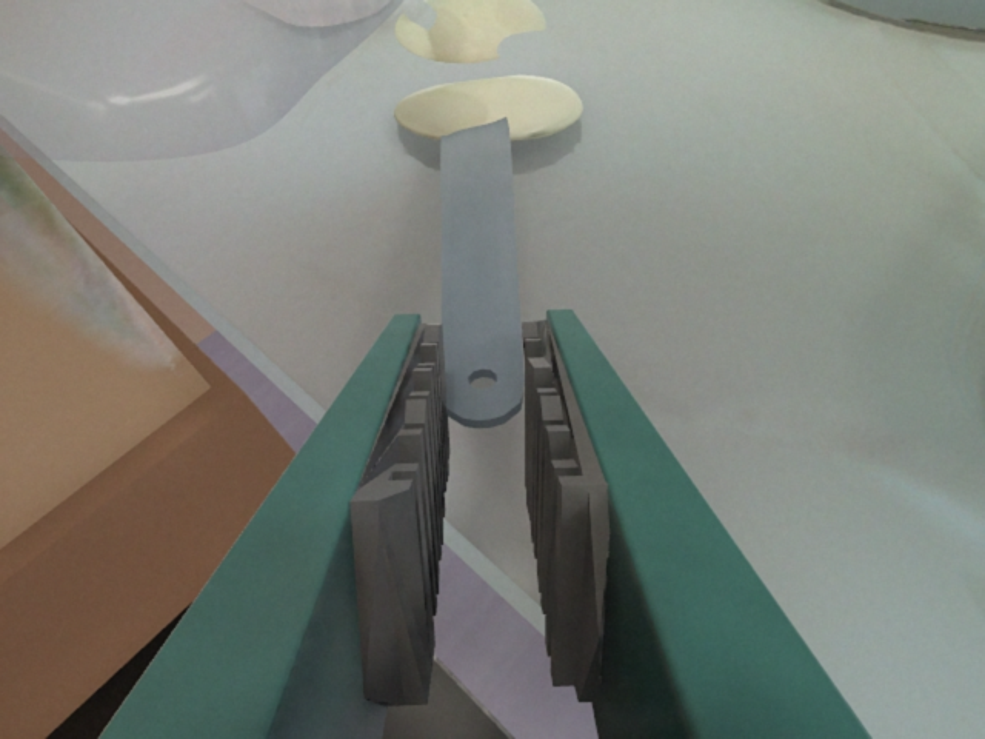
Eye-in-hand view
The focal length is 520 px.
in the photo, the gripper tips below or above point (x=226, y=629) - above
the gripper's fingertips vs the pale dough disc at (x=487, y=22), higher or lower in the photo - lower
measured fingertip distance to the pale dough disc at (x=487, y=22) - 23 cm
